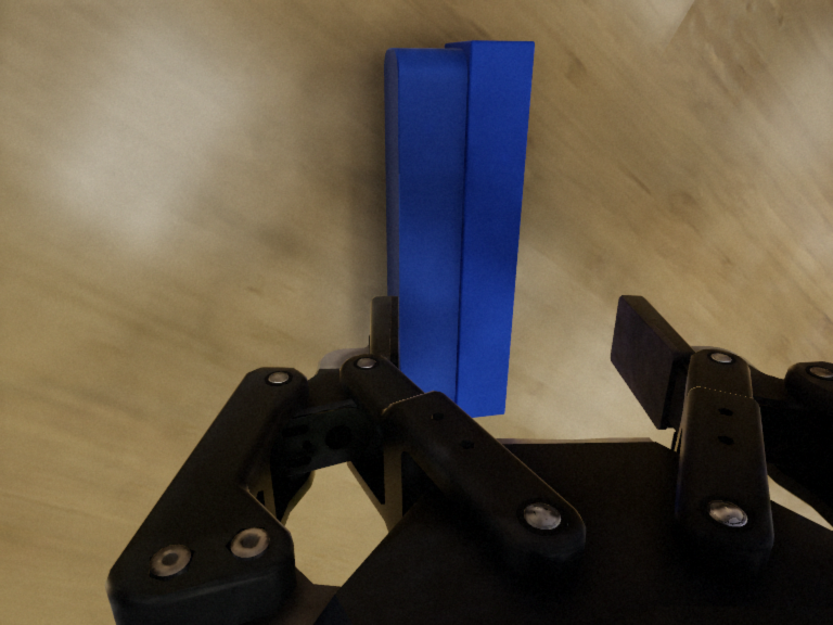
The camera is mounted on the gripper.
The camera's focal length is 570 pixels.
forward distance from the jaw tips along the tool axis to the blue building block - 1.8 cm
the surface at (168, 323) ahead of fingertips along the tool axis - 1.5 cm
EE vertical move in image to aim at the blue building block - up
fingertip distance (the surface at (716, 139)) - 14.4 cm
left or right from the jaws to the surface at (168, 323) - left
the blue building block lateral side relative to the gripper - left
fingertips to the surface at (677, 85) along approach axis - 8.2 cm
